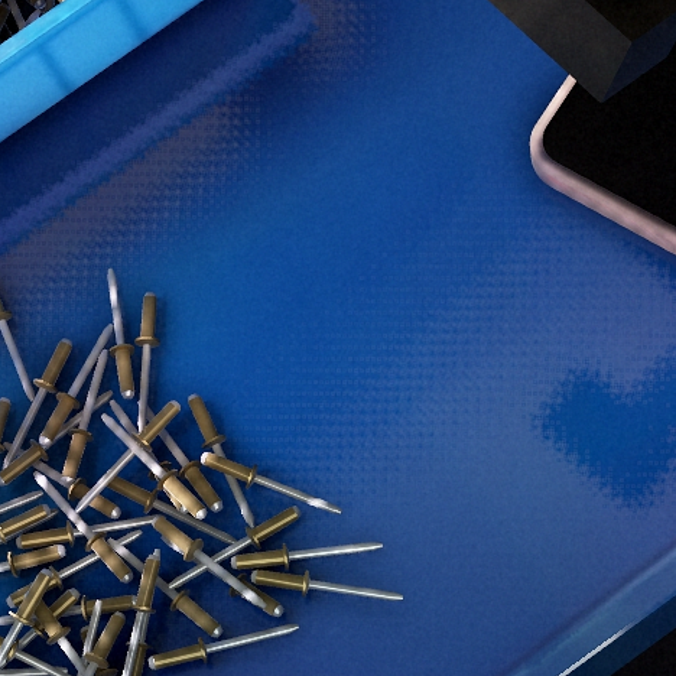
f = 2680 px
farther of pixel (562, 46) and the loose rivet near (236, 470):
the loose rivet near (236, 470)
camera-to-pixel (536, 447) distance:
29.3 in
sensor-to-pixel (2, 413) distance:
30.0 in
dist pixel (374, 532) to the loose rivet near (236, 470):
1.7 in
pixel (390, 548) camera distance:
29.1 in
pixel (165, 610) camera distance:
29.2 in
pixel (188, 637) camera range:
29.0 in
